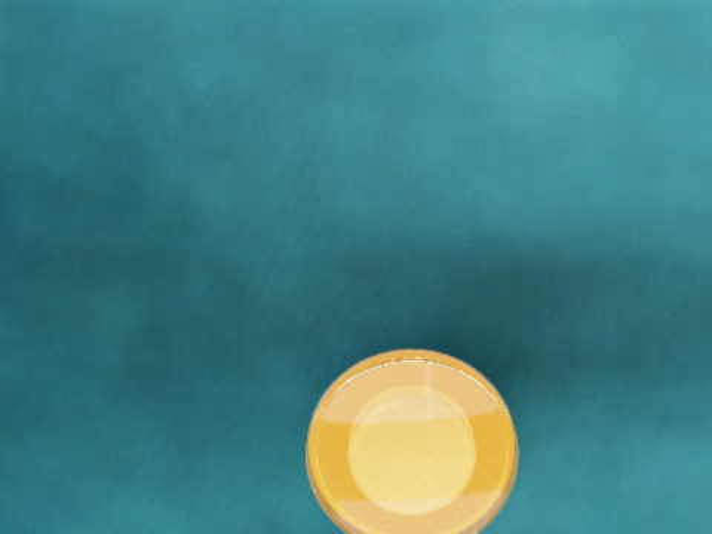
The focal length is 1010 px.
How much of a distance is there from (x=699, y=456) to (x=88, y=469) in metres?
0.089

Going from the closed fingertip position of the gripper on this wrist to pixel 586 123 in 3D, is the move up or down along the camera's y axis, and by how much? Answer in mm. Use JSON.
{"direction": "up", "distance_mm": 34}

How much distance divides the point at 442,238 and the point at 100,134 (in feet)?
0.161

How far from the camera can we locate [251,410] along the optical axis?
0.480ft

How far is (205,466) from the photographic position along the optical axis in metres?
0.148

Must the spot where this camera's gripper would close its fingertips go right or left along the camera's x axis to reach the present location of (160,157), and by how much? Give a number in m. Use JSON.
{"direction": "left", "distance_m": 0.032}

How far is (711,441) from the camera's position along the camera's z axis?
145mm

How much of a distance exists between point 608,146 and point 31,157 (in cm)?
7.9

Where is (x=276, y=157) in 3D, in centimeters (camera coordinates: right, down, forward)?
(-1.1, -1.5, 13.8)

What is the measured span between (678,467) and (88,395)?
0.086 m

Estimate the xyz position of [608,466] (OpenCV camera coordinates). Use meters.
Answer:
(0.037, 0.029, 0.146)

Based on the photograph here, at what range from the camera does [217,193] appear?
14.0 cm

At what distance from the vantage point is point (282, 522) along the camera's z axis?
0.150 m

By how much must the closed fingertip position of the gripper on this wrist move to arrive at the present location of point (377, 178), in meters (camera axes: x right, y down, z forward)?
(-0.002, -0.027, 0.034)

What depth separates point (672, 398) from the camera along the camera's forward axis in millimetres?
144

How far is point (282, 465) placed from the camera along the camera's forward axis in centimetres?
14.8

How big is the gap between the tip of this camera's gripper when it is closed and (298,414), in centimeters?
4.4

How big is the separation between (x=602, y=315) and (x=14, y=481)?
3.52 inches

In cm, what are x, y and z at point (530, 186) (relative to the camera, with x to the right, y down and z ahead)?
(2.4, -1.1, 13.8)

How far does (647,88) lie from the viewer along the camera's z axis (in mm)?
134

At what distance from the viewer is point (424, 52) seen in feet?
0.442

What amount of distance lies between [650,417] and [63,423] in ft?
0.280
